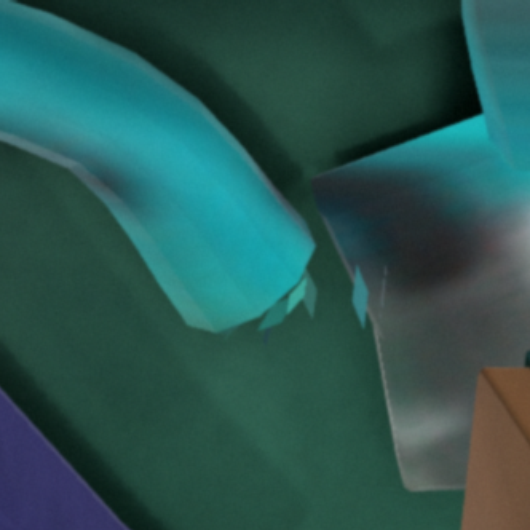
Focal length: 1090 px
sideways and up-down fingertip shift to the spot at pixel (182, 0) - 1 mm right, 25 mm up
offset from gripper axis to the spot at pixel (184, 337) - 1 mm right, 16 mm down
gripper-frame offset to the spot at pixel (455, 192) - 28 mm right, 7 mm up, 42 mm forward
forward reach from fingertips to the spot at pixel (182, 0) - 48 mm
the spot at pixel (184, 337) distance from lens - 135 mm
